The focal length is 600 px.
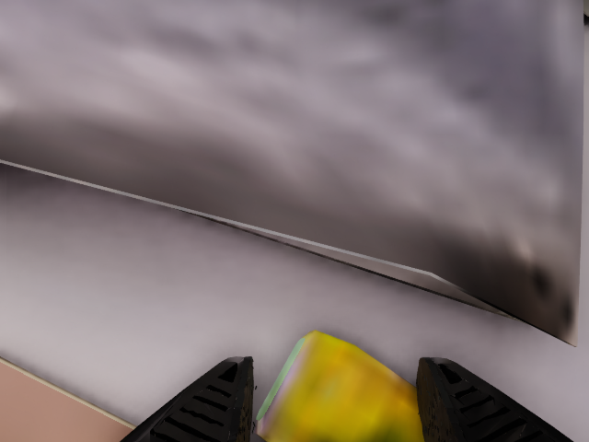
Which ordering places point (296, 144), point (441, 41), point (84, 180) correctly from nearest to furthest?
point (84, 180)
point (296, 144)
point (441, 41)

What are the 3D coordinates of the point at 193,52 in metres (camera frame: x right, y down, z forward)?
(-0.017, -0.029, 0.102)

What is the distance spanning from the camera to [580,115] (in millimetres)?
120

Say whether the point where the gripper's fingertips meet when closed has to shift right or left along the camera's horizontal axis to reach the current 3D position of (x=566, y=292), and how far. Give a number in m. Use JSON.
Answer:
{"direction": "right", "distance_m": 0.041}

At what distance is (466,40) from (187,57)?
0.186ft

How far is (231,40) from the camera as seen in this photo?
108mm

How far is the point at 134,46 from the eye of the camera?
0.097m

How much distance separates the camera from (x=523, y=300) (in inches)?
3.84

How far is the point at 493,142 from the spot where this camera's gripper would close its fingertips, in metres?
0.051

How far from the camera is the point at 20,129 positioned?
76mm

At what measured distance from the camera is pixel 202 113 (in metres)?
0.093

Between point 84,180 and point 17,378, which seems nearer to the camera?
point 84,180

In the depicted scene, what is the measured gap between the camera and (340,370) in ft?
0.358

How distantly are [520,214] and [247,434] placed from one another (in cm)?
6.1

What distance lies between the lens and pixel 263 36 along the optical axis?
0.112 meters

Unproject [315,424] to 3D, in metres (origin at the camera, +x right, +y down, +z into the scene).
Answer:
(0.004, 0.036, 0.105)

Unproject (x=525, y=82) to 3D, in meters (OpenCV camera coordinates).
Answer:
(0.046, -0.028, 0.119)

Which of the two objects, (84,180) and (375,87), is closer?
(84,180)

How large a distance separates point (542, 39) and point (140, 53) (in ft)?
0.267

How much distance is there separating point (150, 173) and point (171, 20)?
3.9 centimetres

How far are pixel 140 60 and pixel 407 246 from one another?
51 millimetres

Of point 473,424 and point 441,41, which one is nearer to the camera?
point 473,424

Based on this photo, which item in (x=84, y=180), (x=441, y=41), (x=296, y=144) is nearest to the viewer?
(x=84, y=180)

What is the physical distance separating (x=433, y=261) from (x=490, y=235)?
0.83 inches

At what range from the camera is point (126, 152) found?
0.080 meters

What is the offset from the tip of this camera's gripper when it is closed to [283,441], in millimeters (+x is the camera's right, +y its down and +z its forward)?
(-9, 12, -6)
